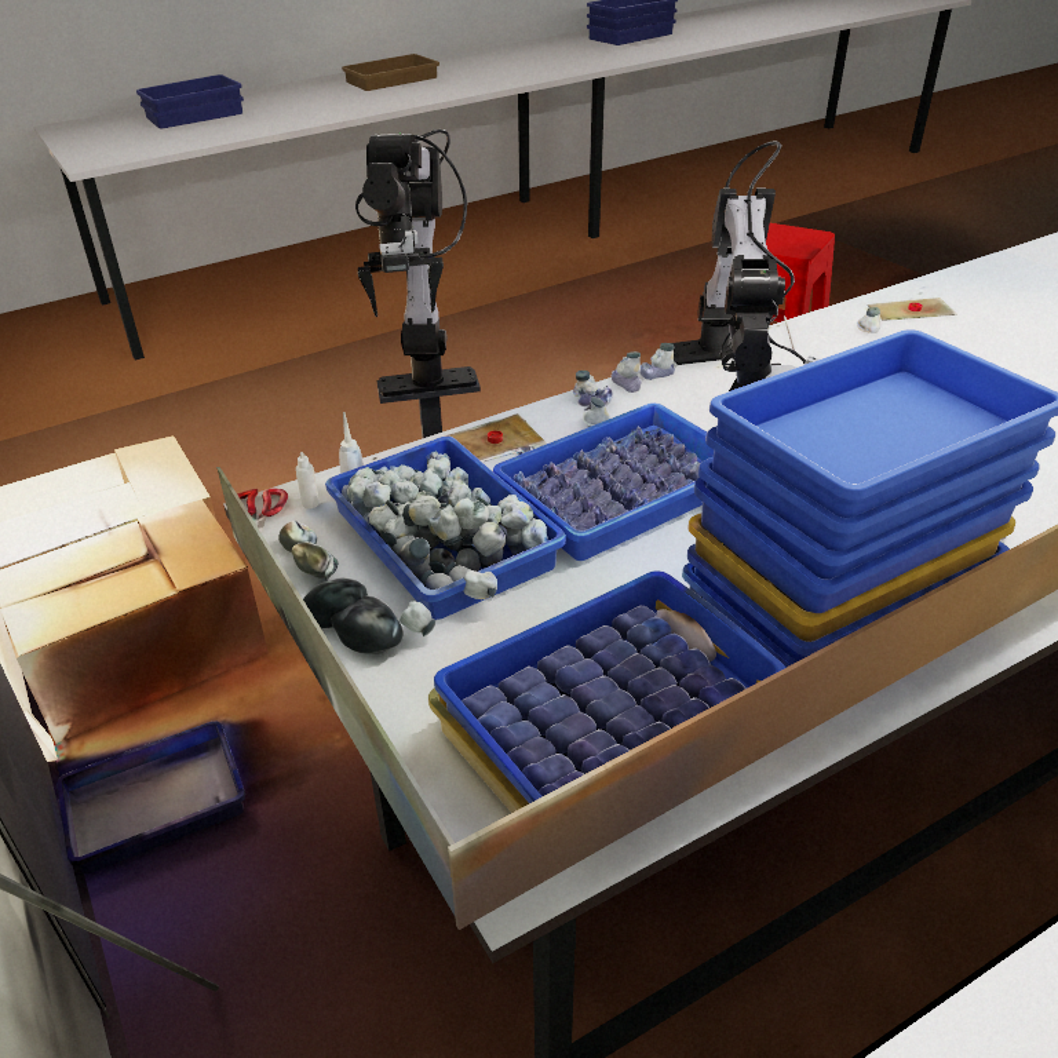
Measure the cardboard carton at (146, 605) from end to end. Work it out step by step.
Physical size ≈ 55.0 cm
Edge pixels: (16, 661), (246, 563)
Apparent size = √((246 - 16)² + (661 - 563)²) = 250 px
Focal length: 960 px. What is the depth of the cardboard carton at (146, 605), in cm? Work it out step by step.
Distance from the camera = focal length × physical size / apparent size = 960 × 55.0 / 250 = 211.2 cm
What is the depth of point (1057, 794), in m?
2.038
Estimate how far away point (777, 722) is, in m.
1.180
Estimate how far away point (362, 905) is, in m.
1.922
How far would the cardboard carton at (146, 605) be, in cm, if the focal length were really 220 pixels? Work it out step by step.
Distance from the camera = focal length × physical size / apparent size = 220 × 55.0 / 250 = 48.4 cm
